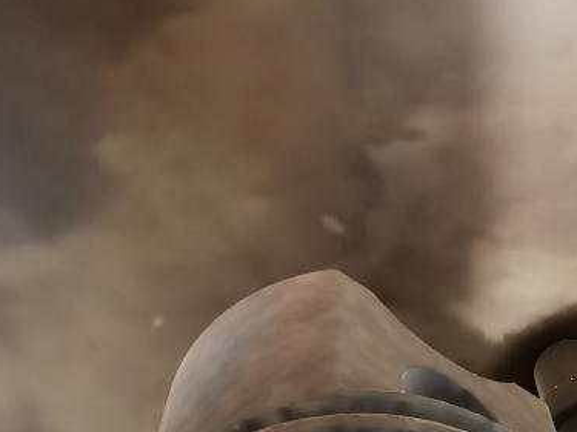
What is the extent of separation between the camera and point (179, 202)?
0.196 m

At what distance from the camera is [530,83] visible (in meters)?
0.180

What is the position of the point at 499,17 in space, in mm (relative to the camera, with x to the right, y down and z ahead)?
(39, -37, 175)

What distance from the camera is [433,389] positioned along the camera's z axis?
0.114m

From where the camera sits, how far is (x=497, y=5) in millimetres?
174

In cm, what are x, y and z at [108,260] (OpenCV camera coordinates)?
(-3.8, 0.9, 20.3)

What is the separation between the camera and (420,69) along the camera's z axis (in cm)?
18.0

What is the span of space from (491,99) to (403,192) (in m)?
0.026

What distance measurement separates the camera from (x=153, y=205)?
0.646ft

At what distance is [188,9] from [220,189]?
0.121 feet

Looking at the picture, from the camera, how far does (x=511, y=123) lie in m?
0.184

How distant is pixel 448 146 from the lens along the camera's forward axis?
0.614 ft

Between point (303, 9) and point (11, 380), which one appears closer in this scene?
point (303, 9)

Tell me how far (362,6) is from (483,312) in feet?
0.234

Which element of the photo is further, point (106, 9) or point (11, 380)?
point (11, 380)

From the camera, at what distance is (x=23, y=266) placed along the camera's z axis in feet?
0.674

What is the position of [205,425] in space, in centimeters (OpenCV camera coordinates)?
(-0.8, 2.1, 9.9)

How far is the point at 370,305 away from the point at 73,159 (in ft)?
0.315

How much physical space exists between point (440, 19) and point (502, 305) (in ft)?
0.209

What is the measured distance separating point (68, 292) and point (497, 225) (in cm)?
9.1
